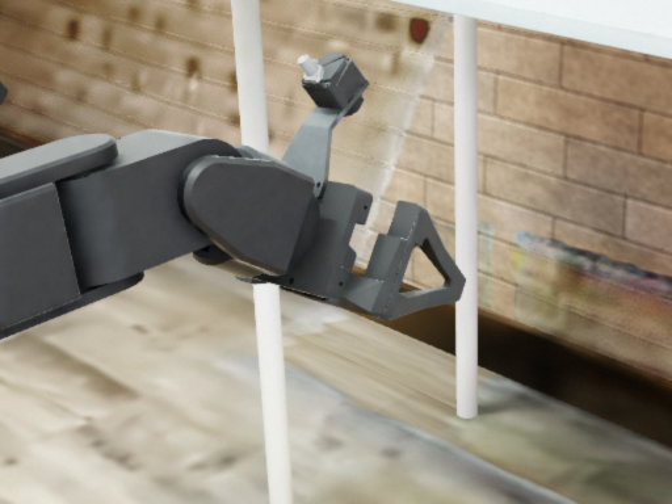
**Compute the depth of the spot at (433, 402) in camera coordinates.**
7.1 feet

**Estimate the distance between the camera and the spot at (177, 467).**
6.6 feet

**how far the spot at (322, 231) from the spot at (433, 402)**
4.3 feet

